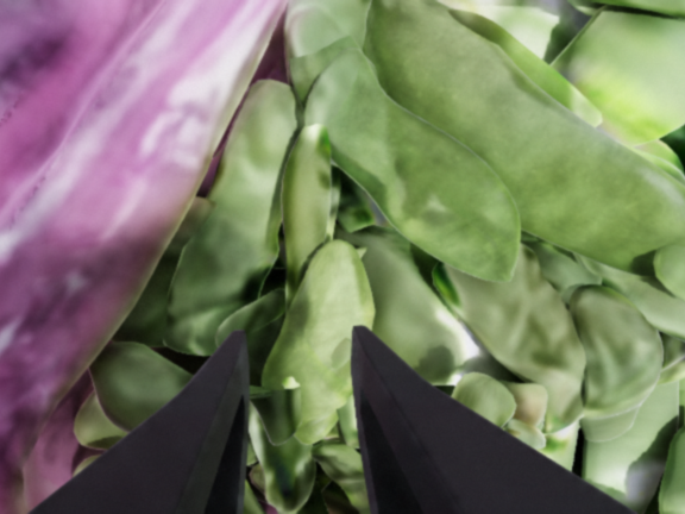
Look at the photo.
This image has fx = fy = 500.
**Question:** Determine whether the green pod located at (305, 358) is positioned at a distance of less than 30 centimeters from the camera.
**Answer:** Yes.

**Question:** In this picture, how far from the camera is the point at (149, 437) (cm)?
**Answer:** 6.5 centimeters.

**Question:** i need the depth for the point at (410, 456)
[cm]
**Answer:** 6.9 centimeters.

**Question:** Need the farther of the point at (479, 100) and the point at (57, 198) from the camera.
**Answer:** The point at (479, 100).

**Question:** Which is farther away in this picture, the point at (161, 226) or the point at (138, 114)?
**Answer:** The point at (161, 226).

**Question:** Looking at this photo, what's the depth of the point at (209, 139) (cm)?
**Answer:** 13.4 centimeters.

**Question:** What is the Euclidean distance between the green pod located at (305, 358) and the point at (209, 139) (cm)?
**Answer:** 7.0 centimeters.

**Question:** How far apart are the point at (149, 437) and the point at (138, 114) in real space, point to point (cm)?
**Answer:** 7.6 centimeters.

